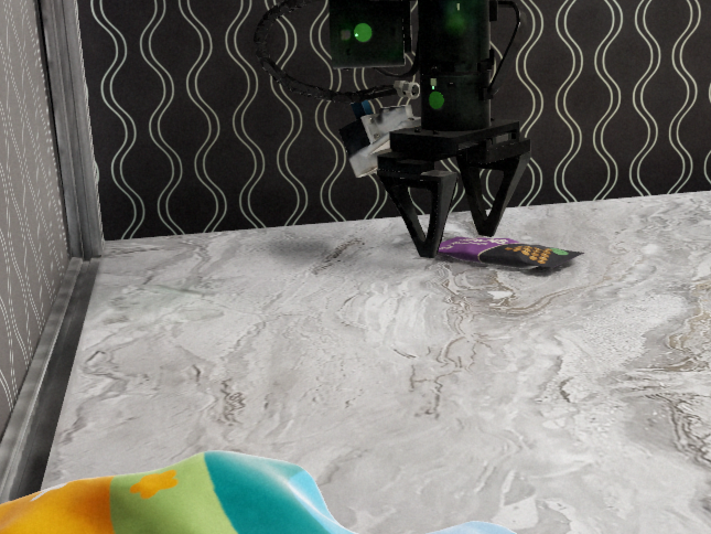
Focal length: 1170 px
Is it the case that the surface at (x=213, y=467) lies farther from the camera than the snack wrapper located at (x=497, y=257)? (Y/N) N.
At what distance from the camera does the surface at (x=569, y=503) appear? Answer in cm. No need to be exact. 54 centimetres.
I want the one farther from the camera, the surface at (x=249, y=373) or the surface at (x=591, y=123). The surface at (x=591, y=123).
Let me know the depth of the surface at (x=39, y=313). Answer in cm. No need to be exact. 92 centimetres.
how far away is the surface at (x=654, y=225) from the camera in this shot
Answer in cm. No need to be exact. 105 centimetres.
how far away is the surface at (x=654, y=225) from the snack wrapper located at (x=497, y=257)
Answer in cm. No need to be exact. 19 centimetres.
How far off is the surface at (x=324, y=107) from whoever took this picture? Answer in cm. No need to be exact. 116 centimetres.
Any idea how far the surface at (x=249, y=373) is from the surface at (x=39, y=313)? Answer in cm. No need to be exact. 27 centimetres.
